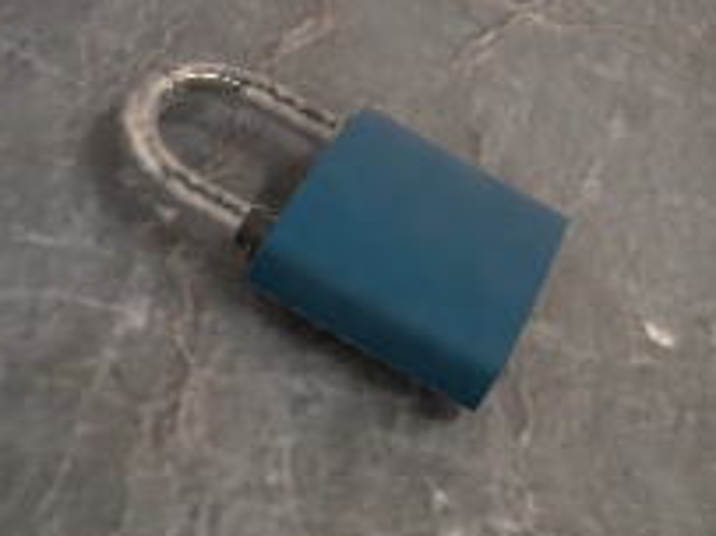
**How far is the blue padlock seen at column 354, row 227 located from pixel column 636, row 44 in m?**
Approx. 0.117 metres

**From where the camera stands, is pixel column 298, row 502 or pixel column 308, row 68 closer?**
Pixel column 298, row 502

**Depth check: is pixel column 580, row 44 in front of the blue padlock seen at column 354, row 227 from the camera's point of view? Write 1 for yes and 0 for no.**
0

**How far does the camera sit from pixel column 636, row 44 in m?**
Approx. 0.270 metres

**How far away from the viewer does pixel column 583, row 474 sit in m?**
Approx. 0.182 metres

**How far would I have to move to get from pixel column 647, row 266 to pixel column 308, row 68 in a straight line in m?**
Approx. 0.063 metres

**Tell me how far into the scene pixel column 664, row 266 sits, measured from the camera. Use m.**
Approx. 0.221 metres

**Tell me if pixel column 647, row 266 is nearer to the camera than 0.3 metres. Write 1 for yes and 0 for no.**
1

